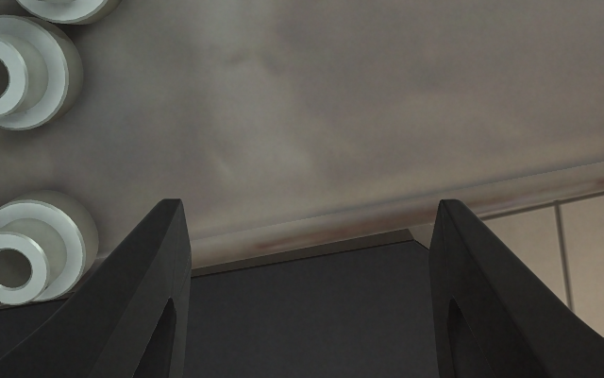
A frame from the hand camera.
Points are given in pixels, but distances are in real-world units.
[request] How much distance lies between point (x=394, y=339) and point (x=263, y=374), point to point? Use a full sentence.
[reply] distance from point (x=394, y=339) to point (x=263, y=374) is roughly 6.1 inches
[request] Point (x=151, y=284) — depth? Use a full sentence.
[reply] From where the picture was taken, point (x=151, y=284) is about 3.1 inches away.
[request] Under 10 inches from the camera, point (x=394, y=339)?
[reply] No.
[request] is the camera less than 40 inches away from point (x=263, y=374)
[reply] Yes.
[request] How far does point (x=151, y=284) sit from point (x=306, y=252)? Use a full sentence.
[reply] The segment joining point (x=306, y=252) and point (x=151, y=284) has a length of 25.1 inches.
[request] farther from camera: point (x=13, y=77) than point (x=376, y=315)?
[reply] No.
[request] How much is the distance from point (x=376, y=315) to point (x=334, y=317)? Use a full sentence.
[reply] The distance of point (x=376, y=315) from point (x=334, y=317) is about 1.8 inches.
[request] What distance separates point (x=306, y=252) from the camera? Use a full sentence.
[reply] Along the camera's viewing axis, point (x=306, y=252) is 28.1 inches out.
